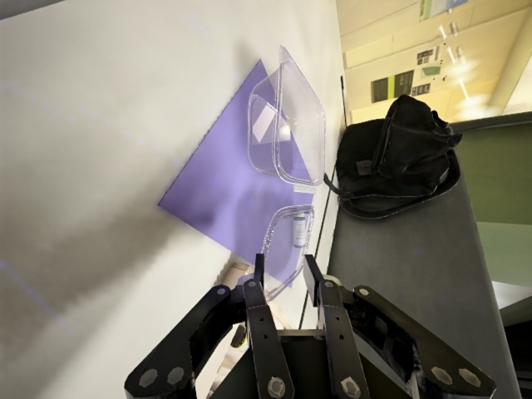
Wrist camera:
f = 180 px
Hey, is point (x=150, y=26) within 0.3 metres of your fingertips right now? Yes
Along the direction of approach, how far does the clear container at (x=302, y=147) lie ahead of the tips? The approach depth from the fingertips to the clear container at (x=302, y=147) is about 0.229 metres.
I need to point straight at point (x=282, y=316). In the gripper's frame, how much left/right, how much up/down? The alignment correction needed for point (x=282, y=316) in the tool frame is 0.011 metres right and 0.167 metres down.
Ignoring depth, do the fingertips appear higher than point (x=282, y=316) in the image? Yes.
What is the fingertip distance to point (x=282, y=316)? The gap from the gripper tips to point (x=282, y=316) is around 0.198 metres.
